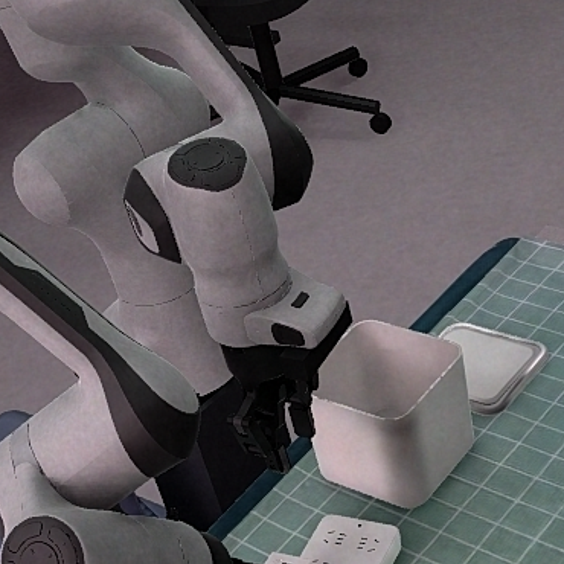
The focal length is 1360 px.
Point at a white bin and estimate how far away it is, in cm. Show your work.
Location: (403, 436)
Edge pixels: (370, 495), (417, 332)
Size in pixels = sqrt((417 - 370)**2 + (495 - 332)**2) = 170 px
Real size ~ 18.9 cm
Depth = focal length * real size / size in pixels = 1360 * 18.9 / 170 = 151.2 cm
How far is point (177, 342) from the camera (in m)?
1.675
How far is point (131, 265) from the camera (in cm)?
160.8
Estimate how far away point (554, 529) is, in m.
1.436
